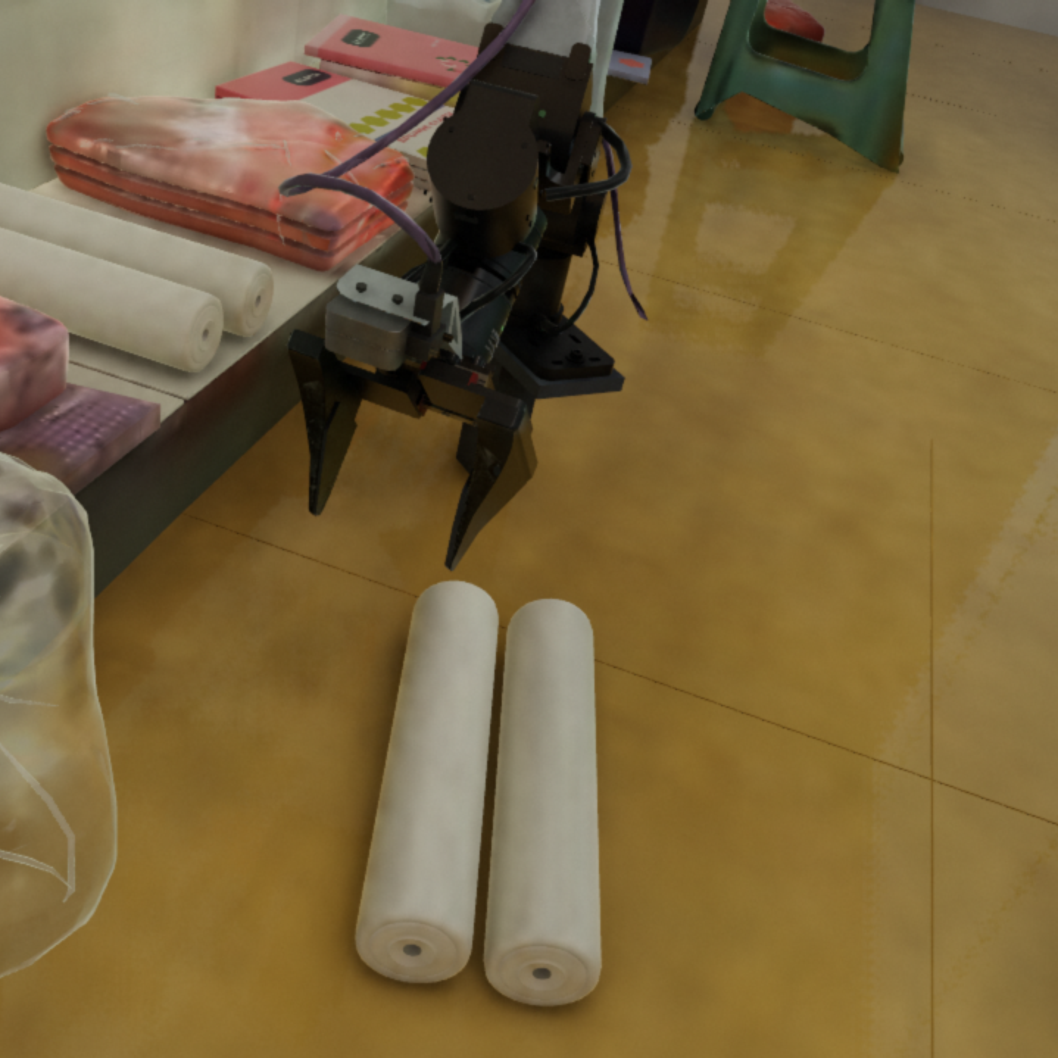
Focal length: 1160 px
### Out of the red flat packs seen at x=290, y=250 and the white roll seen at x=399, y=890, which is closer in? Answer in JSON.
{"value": "white roll"}

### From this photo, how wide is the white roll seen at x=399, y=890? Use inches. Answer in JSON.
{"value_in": 2.4}

